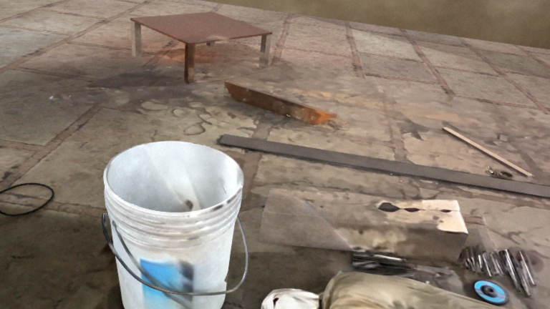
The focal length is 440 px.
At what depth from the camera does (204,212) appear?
0.881 meters

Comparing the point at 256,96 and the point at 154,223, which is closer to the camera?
the point at 154,223

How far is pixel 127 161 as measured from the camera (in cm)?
106.1

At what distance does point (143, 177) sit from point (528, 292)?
3.859ft

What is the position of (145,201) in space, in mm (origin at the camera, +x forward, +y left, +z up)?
(1164, 343, -124)

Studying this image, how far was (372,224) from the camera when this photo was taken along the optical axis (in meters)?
1.363

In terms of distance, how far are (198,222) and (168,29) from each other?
2.014 m

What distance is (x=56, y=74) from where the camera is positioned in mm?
2441

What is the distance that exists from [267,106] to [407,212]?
1.107m

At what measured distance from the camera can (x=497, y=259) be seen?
1.434 m

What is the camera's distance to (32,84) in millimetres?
2273

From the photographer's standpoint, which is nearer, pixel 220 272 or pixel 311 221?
pixel 220 272

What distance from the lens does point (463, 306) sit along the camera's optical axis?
117.9 centimetres

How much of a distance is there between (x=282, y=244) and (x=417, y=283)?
1.374 ft

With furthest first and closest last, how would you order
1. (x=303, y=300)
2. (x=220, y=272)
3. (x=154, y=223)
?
(x=303, y=300) → (x=220, y=272) → (x=154, y=223)

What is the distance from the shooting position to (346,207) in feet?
4.611

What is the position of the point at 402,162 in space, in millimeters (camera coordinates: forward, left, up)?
(1970, -570, -37)
